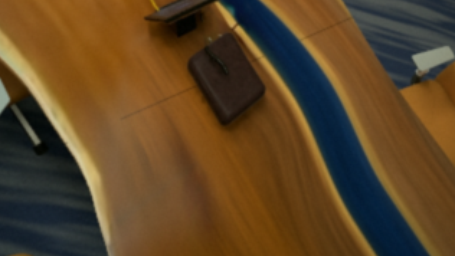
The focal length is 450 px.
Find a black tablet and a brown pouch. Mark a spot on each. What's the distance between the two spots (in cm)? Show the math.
Black tablet: pixel (182, 13), depth ≈ 151.1 cm
Brown pouch: pixel (236, 74), depth ≈ 159.6 cm
Offset in the image plane ≈ 26.7 cm
Depth offset = 159.6 - 151.1 = 8.5 cm
Straight-line distance = sqrt(offset in the image plane^2 + depth offset^2) = sqrt(26.7^2 + 8.5^2) = 28.0 cm
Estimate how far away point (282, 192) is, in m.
1.537
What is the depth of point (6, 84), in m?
1.665
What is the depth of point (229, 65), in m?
1.601
